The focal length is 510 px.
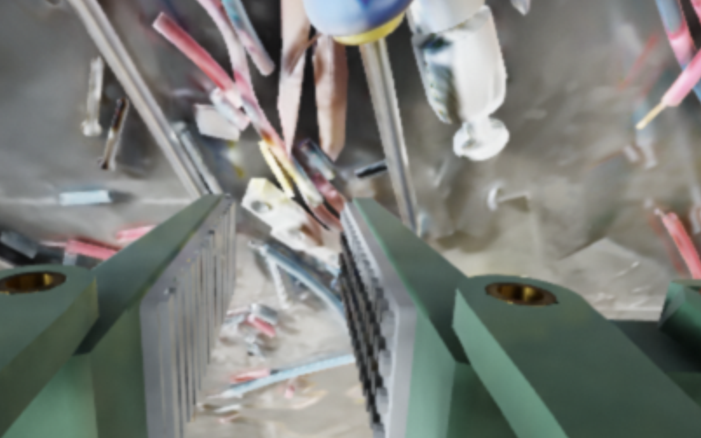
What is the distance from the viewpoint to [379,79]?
0.11 meters

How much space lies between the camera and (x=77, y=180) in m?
0.14

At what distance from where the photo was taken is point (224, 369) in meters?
0.21

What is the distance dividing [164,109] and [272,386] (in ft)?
0.47

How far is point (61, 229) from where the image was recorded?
6.02 inches

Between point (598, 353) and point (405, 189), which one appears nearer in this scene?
point (598, 353)

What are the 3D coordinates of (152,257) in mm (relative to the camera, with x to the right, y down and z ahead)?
(-27, 5, 67)

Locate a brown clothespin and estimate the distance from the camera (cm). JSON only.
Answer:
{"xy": [326, 72], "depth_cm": 11.5}

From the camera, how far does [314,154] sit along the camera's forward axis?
0.14 meters

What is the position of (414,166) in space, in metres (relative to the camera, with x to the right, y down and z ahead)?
(0.017, -0.014, 0.146)

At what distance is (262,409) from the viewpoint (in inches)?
9.37

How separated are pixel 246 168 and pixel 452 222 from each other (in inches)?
2.58

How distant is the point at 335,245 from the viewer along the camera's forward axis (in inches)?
6.03

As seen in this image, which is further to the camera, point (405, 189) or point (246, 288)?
point (246, 288)

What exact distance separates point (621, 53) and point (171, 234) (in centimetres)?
11.2

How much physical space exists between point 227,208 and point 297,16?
1.66 inches

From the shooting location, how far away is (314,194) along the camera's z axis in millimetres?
142

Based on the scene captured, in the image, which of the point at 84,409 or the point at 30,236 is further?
the point at 30,236
